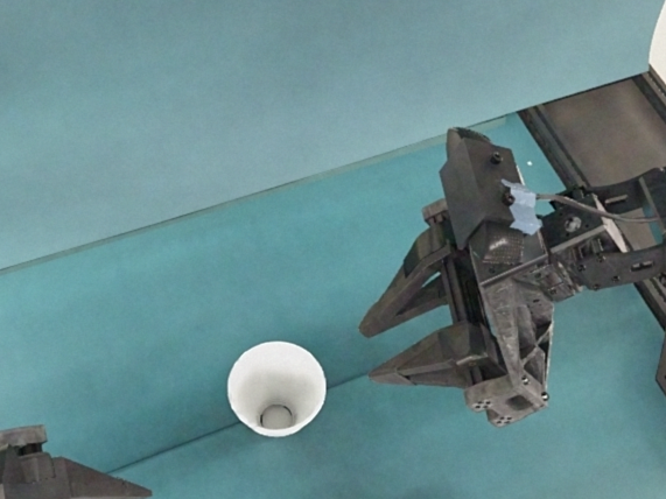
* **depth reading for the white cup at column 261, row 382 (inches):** 31.1
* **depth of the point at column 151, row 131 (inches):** 32.1
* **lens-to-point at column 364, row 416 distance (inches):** 32.0
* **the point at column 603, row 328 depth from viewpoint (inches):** 34.4
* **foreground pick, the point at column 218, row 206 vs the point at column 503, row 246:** point at column 503, row 246
